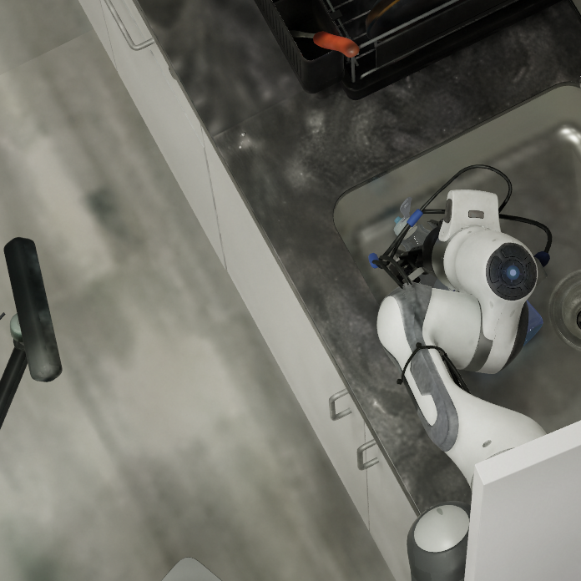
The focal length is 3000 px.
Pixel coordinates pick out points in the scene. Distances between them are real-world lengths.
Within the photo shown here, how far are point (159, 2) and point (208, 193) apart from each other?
0.456 m

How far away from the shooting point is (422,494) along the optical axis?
150.70 inches

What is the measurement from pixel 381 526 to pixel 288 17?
2.792ft

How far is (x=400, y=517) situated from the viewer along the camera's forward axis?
4122 millimetres

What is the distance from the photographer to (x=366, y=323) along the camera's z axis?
3900mm

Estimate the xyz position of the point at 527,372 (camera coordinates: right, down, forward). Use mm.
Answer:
(319, 110, 4023)

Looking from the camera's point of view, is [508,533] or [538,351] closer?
[508,533]

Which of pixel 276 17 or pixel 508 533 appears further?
pixel 276 17

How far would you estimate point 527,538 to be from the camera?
265.8cm

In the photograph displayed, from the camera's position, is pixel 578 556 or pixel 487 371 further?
pixel 487 371

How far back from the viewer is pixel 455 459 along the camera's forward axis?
3.616 meters

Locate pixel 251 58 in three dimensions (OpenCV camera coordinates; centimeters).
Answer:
(-5.2, -31.1, 401.8)

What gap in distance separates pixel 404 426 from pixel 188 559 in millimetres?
341

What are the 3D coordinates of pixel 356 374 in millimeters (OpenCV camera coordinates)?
(85, 109, 3879)

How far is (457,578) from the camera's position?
11.226ft

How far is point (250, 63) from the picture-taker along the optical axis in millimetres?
4016

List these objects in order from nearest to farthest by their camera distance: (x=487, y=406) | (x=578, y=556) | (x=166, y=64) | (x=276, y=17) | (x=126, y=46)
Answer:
(x=578, y=556)
(x=487, y=406)
(x=276, y=17)
(x=166, y=64)
(x=126, y=46)

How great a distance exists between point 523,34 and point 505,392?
0.481 meters

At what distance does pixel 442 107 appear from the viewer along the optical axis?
398.7 centimetres

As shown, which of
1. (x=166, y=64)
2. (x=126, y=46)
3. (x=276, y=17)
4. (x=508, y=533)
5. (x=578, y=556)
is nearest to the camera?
(x=508, y=533)

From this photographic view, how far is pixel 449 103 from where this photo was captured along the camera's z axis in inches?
157.02

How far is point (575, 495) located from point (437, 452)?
4.187ft

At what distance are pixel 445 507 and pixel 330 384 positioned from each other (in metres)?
0.707
